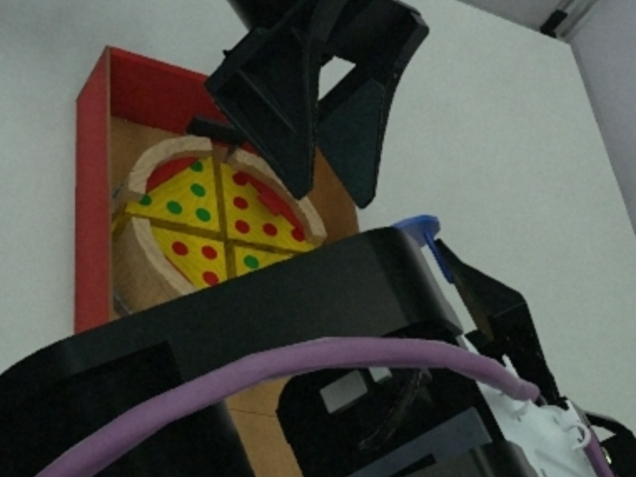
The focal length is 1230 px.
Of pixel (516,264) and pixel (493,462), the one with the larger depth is pixel (516,264).
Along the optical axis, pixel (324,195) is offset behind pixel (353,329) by 25.9in.
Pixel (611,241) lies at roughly 46.5in from the camera.
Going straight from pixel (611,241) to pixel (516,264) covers 5.8in.
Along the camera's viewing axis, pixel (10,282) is 31.7in out.
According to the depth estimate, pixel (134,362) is 12.1in from the camera.
